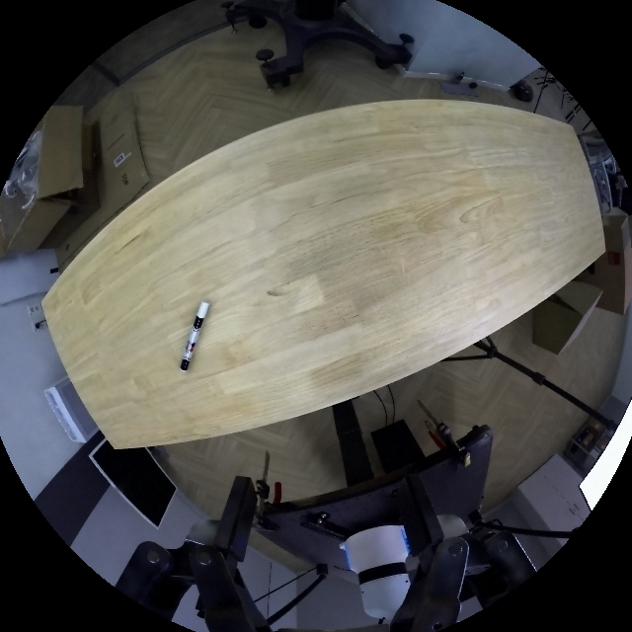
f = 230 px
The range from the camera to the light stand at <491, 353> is 72 centimeters.
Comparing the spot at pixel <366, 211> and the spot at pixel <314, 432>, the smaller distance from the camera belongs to the spot at pixel <366, 211>.
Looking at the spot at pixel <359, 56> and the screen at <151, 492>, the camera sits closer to the spot at pixel <359, 56>.
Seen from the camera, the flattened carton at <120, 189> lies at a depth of 86 centimeters.
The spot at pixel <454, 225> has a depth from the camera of 35 centimeters.
